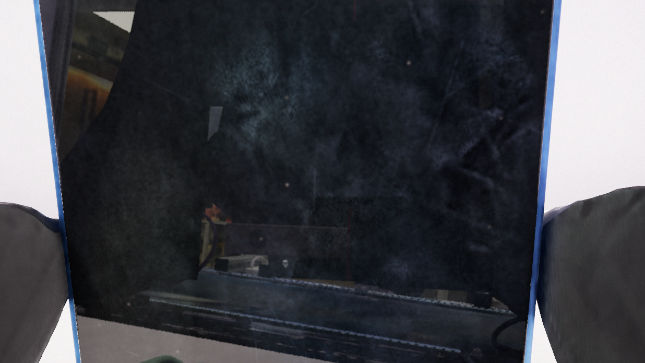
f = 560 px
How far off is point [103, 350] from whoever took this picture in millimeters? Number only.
89

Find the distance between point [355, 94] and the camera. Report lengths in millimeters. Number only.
77

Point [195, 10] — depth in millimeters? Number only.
76

